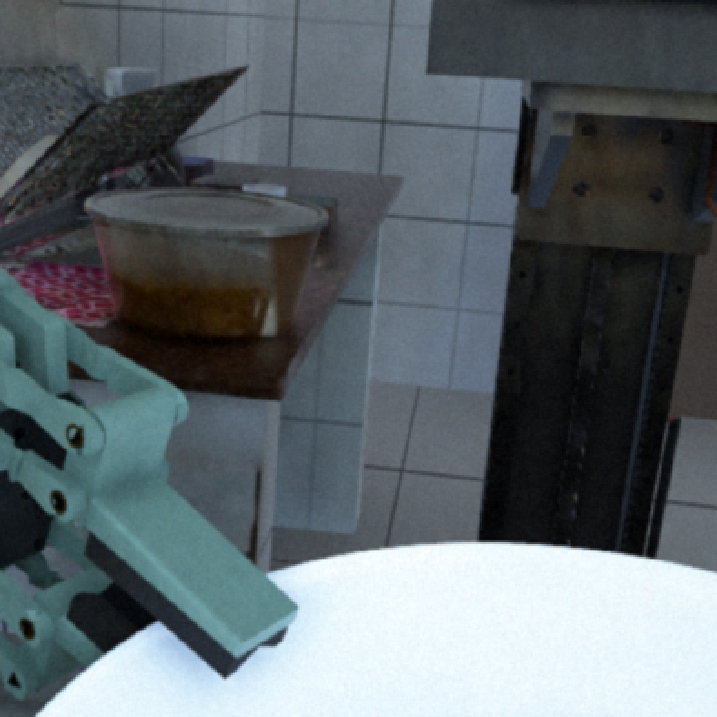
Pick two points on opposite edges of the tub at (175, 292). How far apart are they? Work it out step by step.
Physical size ≈ 22.2 cm
Opposite edges: (105, 277), (303, 287)
Size in pixels = sqrt((303 - 105)^2 + (287 - 277)^2) = 198 px
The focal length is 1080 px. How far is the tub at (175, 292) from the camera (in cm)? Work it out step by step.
Distance from the camera = focal length * physical size / size in pixels = 1080 * 22.2 / 198 = 121.1 cm
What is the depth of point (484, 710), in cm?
27.2
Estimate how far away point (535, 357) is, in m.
0.904
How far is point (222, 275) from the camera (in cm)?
114.3
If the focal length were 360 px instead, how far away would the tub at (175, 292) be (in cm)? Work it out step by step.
Distance from the camera = focal length * physical size / size in pixels = 360 * 22.2 / 198 = 40.4 cm
